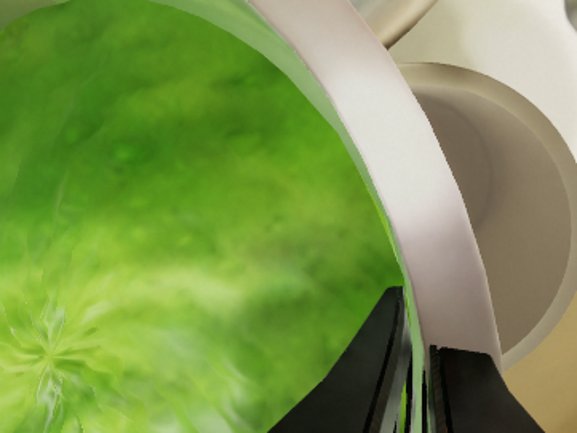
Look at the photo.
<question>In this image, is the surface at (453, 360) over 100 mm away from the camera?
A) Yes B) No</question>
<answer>B</answer>
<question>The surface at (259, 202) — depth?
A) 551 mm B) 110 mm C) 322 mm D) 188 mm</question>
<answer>B</answer>
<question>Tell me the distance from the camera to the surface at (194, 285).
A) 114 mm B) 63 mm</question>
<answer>A</answer>
